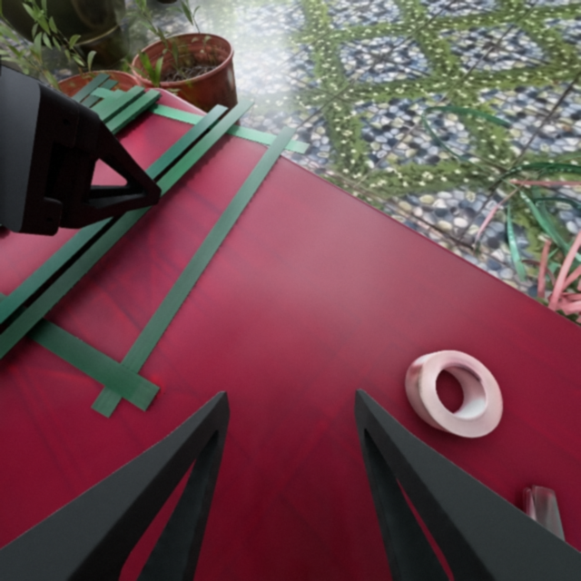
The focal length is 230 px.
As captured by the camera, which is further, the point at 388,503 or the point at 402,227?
the point at 402,227

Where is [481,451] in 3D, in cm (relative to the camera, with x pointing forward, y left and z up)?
(13.0, -11.0, -9.3)

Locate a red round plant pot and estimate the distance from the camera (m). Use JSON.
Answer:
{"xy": [124, 83], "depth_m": 0.775}

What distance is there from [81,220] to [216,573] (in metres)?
0.211

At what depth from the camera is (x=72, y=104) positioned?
3.93 inches

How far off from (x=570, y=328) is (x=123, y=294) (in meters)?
0.324

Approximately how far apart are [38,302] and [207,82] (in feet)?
2.838

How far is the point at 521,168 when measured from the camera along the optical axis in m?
0.833

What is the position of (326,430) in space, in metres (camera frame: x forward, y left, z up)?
(0.137, -0.022, -0.085)

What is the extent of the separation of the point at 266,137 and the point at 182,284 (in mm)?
180

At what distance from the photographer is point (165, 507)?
0.126m

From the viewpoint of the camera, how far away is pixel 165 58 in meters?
0.843

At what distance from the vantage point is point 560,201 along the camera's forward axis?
0.760m

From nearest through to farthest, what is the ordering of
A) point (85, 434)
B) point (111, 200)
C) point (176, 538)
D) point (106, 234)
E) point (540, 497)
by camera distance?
point (176, 538)
point (540, 497)
point (85, 434)
point (111, 200)
point (106, 234)

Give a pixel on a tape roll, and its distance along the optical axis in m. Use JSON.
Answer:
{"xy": [419, 379], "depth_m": 0.129}

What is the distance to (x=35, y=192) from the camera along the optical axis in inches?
4.00

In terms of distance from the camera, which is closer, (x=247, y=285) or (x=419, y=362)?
(x=419, y=362)

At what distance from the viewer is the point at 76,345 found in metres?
0.161

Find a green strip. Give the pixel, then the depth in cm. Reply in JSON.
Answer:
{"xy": [95, 253], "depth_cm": 18.4}

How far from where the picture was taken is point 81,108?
0.109 m
